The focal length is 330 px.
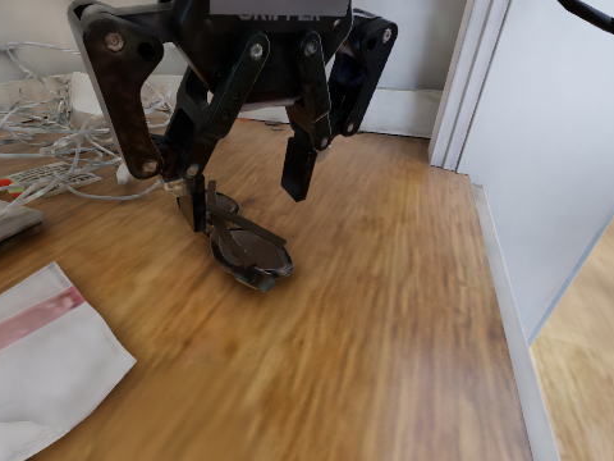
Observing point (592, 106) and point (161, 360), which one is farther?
point (592, 106)

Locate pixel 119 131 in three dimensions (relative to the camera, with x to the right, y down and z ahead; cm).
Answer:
(-6.9, -3.6, 11.3)

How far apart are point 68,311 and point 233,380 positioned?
90 millimetres

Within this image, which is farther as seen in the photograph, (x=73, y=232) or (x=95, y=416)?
(x=73, y=232)

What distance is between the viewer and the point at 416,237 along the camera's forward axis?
0.777 feet

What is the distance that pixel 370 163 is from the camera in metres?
0.36

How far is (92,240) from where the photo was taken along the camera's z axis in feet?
0.69

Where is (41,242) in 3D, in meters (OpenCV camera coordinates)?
(-0.181, 0.008, 0.203)

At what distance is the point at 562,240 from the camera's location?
34.7cm

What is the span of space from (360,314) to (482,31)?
268 millimetres

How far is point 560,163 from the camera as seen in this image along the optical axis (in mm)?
314

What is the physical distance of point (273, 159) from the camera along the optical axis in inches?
14.03

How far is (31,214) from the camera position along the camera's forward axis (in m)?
0.21

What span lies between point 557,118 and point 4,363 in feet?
1.33

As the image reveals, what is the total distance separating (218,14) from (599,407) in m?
1.28

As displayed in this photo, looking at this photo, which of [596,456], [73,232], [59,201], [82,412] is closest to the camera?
[82,412]

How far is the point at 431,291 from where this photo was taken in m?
0.19
